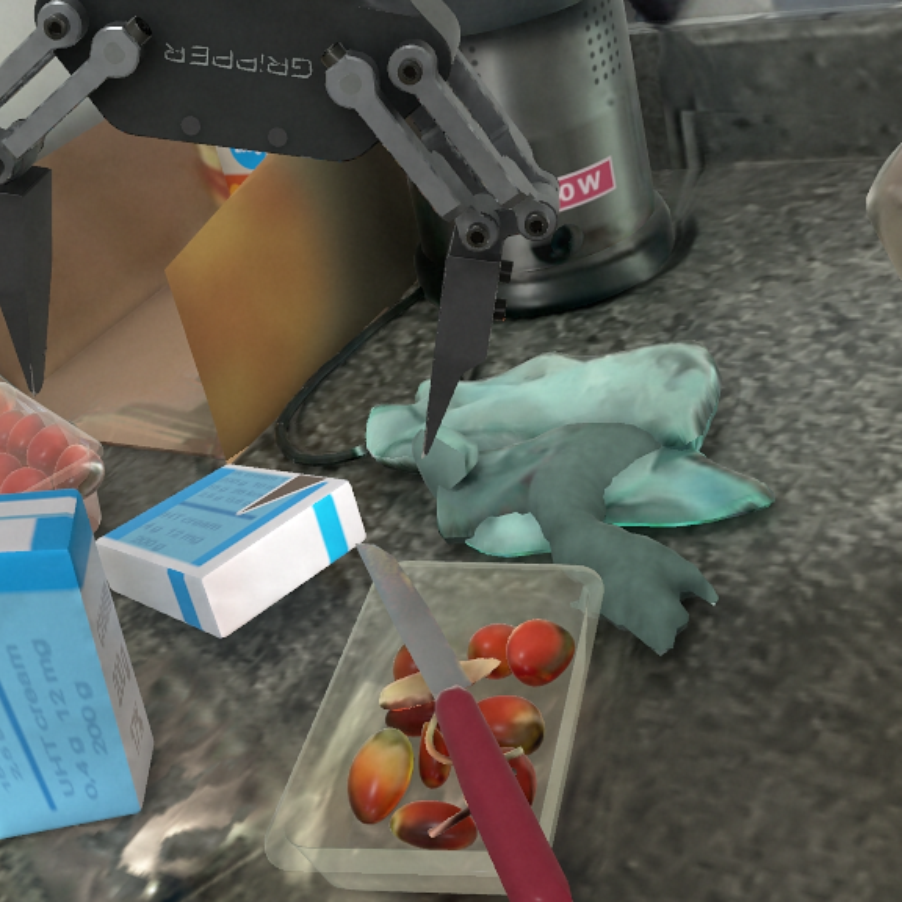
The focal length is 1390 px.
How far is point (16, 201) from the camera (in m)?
0.333
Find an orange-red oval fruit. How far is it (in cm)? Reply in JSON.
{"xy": [368, 772], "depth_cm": 46.5}
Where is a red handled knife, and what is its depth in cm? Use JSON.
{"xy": [484, 771], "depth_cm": 42.2}
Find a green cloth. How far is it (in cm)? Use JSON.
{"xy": [517, 479], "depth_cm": 58.2}
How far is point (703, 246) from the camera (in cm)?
78.8
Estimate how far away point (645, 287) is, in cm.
76.3
